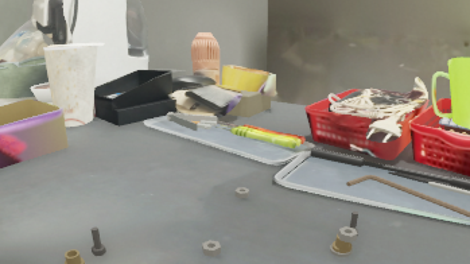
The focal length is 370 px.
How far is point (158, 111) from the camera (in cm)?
58.8
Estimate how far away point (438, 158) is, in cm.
37.4
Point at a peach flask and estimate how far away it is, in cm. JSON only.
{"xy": [205, 54], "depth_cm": 68.4}
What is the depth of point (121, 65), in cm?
72.5
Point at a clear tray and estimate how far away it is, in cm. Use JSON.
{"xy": [257, 146], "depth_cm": 44.6}
